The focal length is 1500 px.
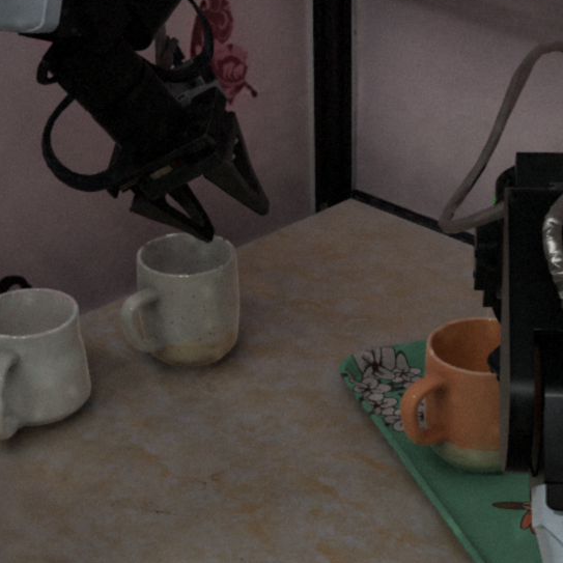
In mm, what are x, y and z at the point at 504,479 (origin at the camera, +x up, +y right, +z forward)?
(-153, 172, 1168)

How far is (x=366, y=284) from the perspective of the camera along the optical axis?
1466 millimetres

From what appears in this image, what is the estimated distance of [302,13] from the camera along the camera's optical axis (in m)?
1.602

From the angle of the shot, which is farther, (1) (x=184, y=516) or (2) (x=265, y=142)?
(2) (x=265, y=142)

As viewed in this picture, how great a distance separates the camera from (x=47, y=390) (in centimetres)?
123.0

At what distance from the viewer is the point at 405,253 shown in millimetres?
1525

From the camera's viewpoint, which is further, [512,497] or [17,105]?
[17,105]

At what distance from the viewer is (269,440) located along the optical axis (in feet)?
4.029

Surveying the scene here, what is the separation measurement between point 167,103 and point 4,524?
1.117 ft

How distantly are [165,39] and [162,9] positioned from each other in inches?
3.26

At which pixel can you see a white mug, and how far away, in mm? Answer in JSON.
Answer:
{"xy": [25, 352], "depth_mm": 1213}

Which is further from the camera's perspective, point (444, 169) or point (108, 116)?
point (444, 169)

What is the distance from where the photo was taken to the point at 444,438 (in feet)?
3.796

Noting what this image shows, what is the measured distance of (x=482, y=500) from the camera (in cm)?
114.5

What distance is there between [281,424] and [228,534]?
15.3cm

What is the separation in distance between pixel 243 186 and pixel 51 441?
27.1 centimetres

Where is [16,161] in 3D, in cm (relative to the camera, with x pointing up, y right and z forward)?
(11.3, -24.9, 140.2)

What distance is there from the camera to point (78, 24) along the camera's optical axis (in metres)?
1.034

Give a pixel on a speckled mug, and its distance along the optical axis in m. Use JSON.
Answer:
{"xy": [198, 284], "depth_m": 1.282}
